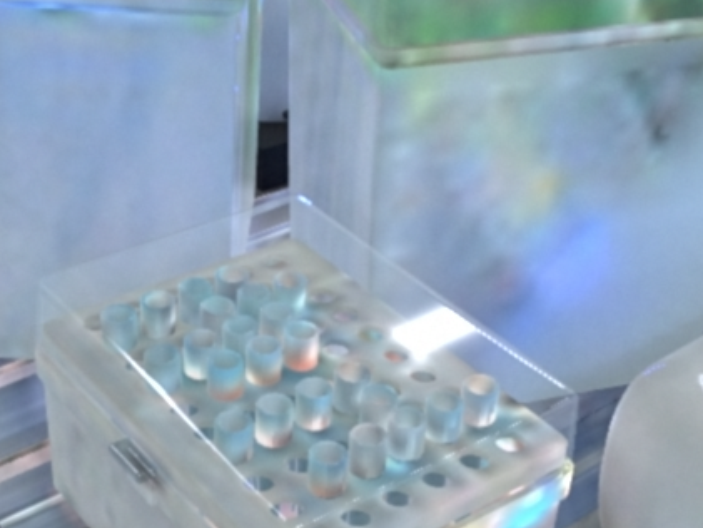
distance from the point at (234, 121) to the white tip box at (423, 445) is roughly 12.8 cm
The distance from the point at (558, 366) to the point at (234, 209) is 11.0 cm.
The distance between the camera and the white tip box at (423, 445) comes out to 29.2 cm.
